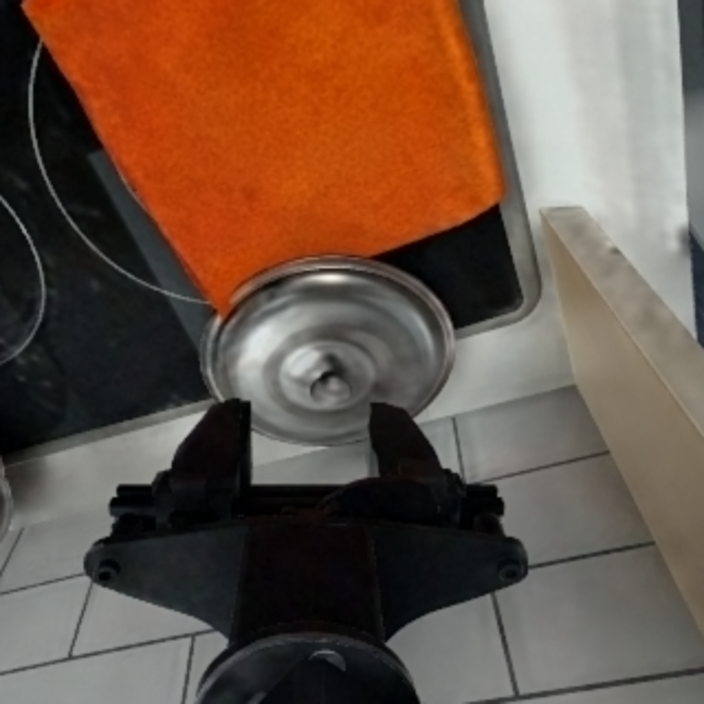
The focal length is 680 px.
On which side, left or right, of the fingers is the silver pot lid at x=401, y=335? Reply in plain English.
Confirmed: right.
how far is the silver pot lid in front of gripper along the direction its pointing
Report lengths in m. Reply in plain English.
The silver pot lid is 0.020m ahead.
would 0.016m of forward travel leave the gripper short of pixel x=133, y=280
Yes
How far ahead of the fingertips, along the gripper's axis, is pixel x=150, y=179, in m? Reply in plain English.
Looks like 0.008m.
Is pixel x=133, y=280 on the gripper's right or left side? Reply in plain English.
Easy: left.
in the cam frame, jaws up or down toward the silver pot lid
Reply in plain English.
Up, as the camera sees it.
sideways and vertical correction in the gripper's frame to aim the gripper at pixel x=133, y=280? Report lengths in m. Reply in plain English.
Move the gripper 0.060m left and 0.043m up.
